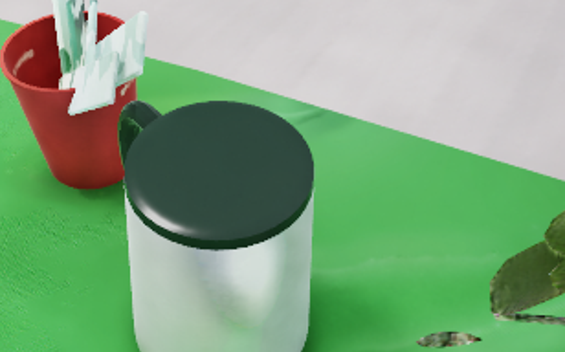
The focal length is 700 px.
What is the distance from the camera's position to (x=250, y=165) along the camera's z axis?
0.255 m

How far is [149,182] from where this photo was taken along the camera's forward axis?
0.811 ft

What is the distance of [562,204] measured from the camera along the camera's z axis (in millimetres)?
406

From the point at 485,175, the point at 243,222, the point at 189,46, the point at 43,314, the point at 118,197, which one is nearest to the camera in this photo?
the point at 243,222

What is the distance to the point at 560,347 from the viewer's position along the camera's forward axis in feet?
1.115

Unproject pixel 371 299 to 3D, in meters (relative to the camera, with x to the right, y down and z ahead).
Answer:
(0.044, 0.061, 0.353)

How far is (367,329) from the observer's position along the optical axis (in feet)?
1.118

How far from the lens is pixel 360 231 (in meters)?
0.383

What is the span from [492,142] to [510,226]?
1.241 metres

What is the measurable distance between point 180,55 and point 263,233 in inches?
62.19

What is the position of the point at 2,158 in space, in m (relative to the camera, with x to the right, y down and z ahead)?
(-0.165, -0.010, 0.407)

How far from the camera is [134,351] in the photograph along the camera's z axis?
12.79 inches

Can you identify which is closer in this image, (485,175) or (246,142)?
(246,142)

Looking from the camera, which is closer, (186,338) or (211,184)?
(211,184)

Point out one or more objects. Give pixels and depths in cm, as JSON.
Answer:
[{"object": "white lidded mug", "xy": [221, 164], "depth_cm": 25.5}, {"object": "red cup", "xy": [72, 99], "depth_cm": 33.6}]

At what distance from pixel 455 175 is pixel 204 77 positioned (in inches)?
6.96

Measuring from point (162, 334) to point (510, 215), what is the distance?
0.213 m

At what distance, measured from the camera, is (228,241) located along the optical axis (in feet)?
0.772
